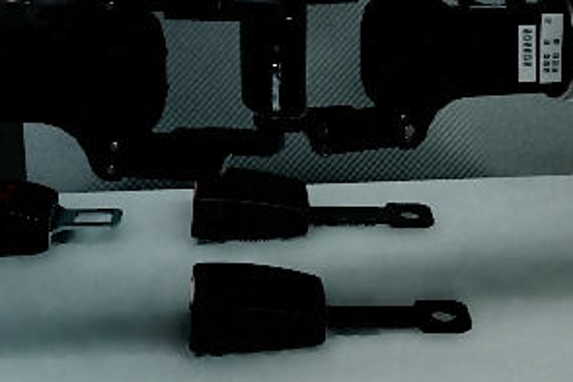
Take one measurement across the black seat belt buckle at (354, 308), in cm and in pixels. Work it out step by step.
True size ≈ 16.0 cm
Edge pixels: (191, 308), (467, 308)
Size in pixels = 467 − 191 = 276 px
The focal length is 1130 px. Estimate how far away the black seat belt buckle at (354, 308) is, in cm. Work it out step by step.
Distance from the camera = focal length × true size / size in pixels = 1130 × 16.0 / 276 = 65.5 cm
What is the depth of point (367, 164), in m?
0.852
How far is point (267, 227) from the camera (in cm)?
71.3
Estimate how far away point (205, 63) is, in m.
0.823
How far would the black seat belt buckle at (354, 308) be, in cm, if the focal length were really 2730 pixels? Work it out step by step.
Distance from the camera = focal length × true size / size in pixels = 2730 × 16.0 / 276 = 158.3 cm
